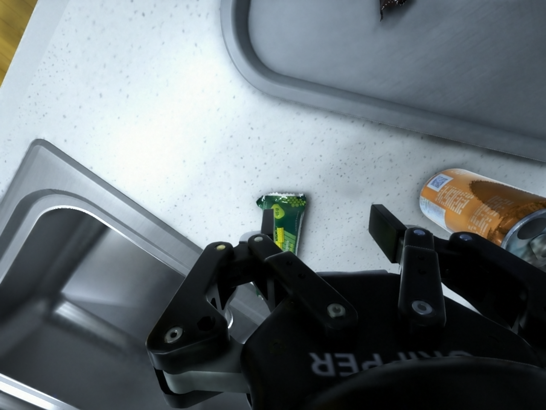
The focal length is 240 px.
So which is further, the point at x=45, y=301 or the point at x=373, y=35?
The point at x=45, y=301.
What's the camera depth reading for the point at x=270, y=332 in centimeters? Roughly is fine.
About 7 cm.
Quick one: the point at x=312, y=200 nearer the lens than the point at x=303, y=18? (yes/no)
No.
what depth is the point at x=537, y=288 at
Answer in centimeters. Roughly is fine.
About 8 cm.
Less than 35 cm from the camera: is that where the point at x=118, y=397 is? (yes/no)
No.
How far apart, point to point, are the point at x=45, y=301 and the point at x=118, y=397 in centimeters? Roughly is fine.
About 23 cm.
